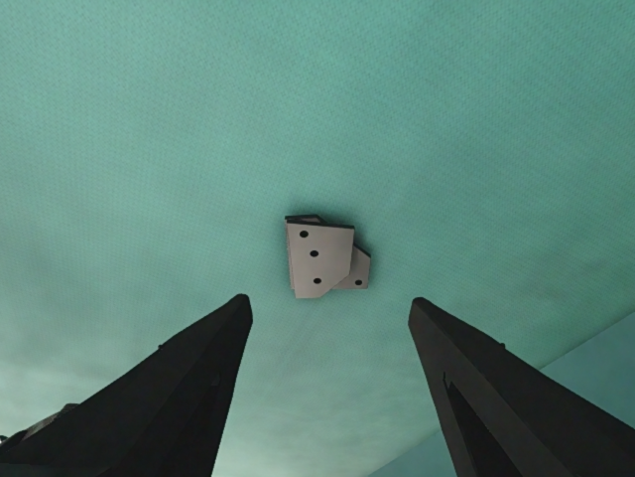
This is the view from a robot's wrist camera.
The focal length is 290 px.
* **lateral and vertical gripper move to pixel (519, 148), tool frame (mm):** right 99, up 48
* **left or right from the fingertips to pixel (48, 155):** left
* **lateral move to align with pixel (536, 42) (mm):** right 88
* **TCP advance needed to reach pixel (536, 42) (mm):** 66
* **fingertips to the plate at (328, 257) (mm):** 83
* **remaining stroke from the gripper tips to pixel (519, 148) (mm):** 76
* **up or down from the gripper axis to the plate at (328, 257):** down
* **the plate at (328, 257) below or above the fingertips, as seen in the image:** above
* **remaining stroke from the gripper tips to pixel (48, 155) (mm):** 79
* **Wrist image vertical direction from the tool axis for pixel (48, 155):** up
